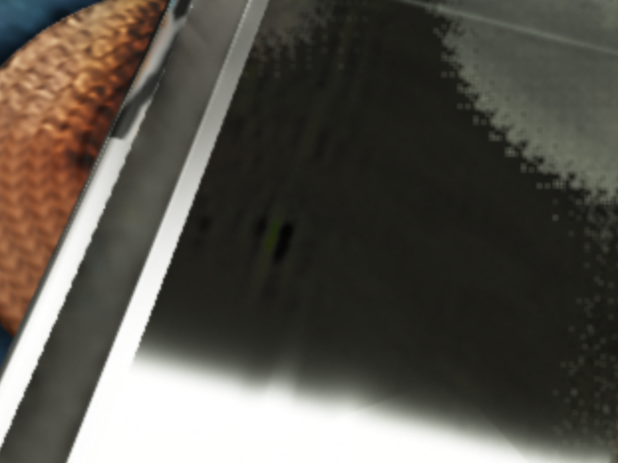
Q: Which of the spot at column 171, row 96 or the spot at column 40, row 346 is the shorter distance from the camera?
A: spot at column 40, row 346
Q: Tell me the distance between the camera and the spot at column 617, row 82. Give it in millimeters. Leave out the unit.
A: 355
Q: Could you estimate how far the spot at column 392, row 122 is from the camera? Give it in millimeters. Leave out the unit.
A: 334
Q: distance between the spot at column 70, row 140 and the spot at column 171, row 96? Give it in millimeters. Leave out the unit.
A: 25
